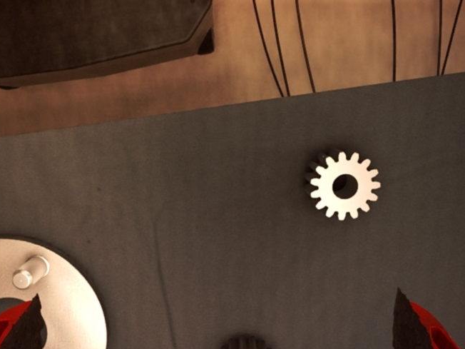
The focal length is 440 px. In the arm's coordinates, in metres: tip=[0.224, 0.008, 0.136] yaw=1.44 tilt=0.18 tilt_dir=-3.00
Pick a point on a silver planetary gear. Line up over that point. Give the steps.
Silver planetary gear: at (354, 170)
Where the gripper would land: (222, 194)
Error right in the image: about 0.078 m
Error up in the image: about 0.019 m
Image right, in the arm's axes = (cos(yaw), sin(yaw)) = (cos(1.44), sin(1.44)) = (0.130, 0.991)
Image up, in the arm's axes = (-sin(yaw), cos(yaw)) = (-0.991, 0.130)
Move = error right * image right + error up * image up = 0.078 * (0.130, 0.991) + 0.019 * (-0.991, 0.130) = (-0.009, 0.080) m
Goal = tip + move = (0.224, 0.008) + (-0.009, 0.080) = (0.215, 0.088) m
Length of the move = sqrt((-0.009)^2 + 0.080^2) = 0.081 m
Lined up to begin with (within 0.02 m)? 0.081 >= 0.02, so no
